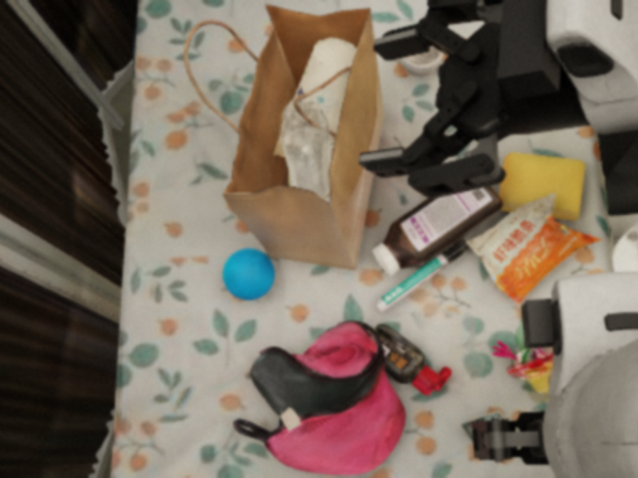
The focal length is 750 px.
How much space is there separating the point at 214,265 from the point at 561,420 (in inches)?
25.07

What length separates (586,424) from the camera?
0.988ft

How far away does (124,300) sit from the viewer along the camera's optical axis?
0.94m

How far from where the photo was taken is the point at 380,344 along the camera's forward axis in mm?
839

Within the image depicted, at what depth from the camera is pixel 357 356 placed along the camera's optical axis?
0.84 m

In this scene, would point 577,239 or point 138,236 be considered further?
point 138,236

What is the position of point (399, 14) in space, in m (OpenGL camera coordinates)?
(0.108, 0.302, -1.006)

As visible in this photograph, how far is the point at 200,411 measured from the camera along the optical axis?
0.90 metres

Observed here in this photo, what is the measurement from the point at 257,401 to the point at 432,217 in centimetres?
30.1

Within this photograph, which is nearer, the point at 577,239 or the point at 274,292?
the point at 577,239

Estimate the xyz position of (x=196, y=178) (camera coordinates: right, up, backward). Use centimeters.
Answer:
(-15.8, 7.8, -97.5)

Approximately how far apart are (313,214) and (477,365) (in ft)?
0.95

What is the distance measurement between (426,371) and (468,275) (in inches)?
5.20

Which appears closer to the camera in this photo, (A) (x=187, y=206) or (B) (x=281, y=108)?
(B) (x=281, y=108)

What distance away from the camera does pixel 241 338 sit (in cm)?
91.6

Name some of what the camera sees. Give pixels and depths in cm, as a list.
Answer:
- yellow sponge (550, 174): 89.8 cm
- dark brown bottle (451, 218): 88.5 cm
- brown paper bag (335, 229): 76.3 cm
- blue ball (245, 278): 87.1 cm

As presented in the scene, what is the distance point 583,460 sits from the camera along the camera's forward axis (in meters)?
0.31

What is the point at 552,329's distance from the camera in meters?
0.42
